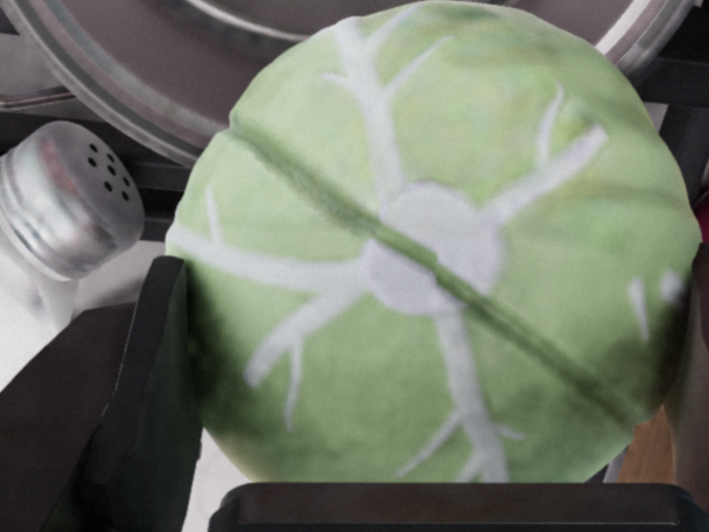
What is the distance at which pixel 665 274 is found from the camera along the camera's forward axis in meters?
0.136

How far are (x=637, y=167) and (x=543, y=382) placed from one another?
0.024 metres

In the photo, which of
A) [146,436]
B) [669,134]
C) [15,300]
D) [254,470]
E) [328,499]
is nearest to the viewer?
[328,499]

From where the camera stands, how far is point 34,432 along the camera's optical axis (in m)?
0.119

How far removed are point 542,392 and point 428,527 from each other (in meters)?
0.056

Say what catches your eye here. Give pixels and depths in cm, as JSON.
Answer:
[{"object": "green cabbage", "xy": [497, 203], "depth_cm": 12.8}]

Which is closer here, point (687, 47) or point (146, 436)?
point (146, 436)

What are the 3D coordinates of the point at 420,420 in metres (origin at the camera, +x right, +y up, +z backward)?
(0.006, -0.015, -0.131)

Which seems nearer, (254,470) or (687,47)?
(254,470)

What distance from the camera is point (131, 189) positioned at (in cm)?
22.8

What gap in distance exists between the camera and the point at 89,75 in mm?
184

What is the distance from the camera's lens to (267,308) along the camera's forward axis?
0.436ft

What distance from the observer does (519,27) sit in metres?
0.141

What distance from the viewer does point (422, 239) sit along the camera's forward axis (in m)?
0.128

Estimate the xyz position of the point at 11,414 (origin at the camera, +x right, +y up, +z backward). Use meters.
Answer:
(-0.030, -0.013, -0.123)

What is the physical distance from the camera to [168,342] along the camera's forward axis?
133 mm

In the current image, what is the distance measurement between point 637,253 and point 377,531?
0.210 ft
